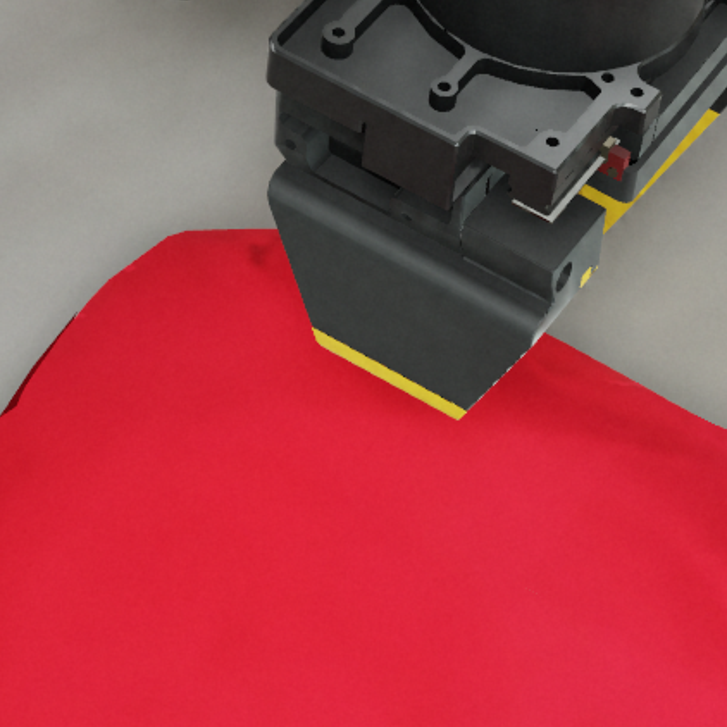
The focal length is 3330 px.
point (584,190) depth value:
69.3 centimetres.
line length point (714,460) to point (528,9):
13.0 centimetres.
direct distance point (610,192)–point (584,190):
8.0 centimetres.
camera depth of point (560,171):
58.9 centimetres.
